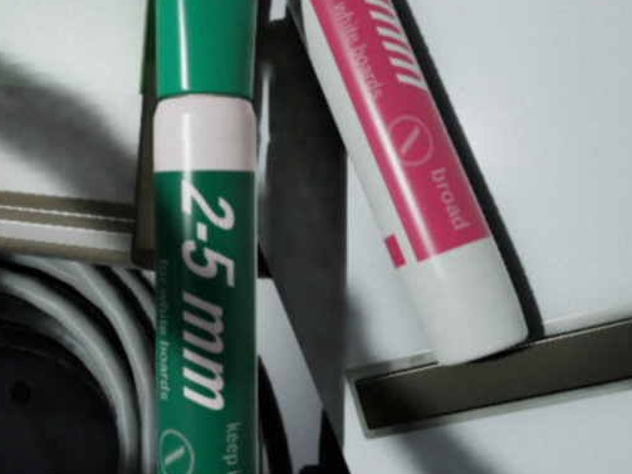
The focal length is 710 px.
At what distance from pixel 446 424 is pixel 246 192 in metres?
0.058

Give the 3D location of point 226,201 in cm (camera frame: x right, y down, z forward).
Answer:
(-1.4, -0.6, 11.2)

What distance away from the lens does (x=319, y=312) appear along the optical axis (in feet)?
0.469

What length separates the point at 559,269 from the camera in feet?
0.418

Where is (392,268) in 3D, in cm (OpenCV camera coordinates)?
(1.4, 0.6, 13.8)

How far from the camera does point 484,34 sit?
0.430 ft

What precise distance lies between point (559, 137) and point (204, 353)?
0.232 ft

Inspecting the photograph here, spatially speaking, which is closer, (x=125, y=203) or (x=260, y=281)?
(x=125, y=203)

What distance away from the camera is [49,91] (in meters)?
0.121

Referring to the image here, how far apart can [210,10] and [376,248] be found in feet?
0.180

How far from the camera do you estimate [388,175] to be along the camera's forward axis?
120mm

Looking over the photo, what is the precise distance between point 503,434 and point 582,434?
1.3 centimetres

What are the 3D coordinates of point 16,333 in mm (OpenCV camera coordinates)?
(-77, 25, 177)

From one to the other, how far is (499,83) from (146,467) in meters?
0.104

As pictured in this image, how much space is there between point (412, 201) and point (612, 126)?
0.119ft

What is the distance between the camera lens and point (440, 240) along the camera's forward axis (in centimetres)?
11.7

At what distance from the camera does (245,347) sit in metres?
0.115

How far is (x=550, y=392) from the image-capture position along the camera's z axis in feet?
0.410

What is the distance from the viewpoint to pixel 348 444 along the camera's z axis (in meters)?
0.141
